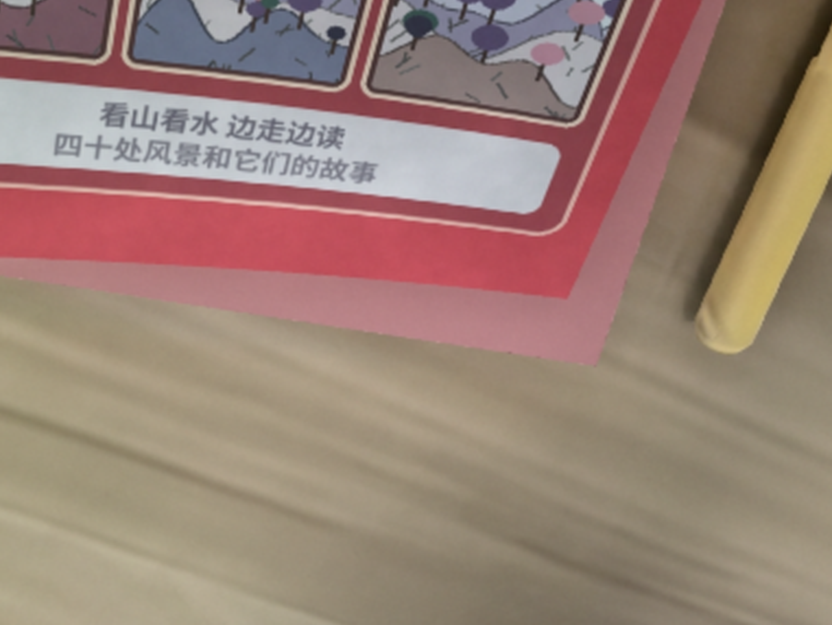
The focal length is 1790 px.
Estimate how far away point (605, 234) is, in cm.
34.0
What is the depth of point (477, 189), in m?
0.318
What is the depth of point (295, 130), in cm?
31.0
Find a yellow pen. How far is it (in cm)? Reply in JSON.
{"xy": [765, 239], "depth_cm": 33.8}
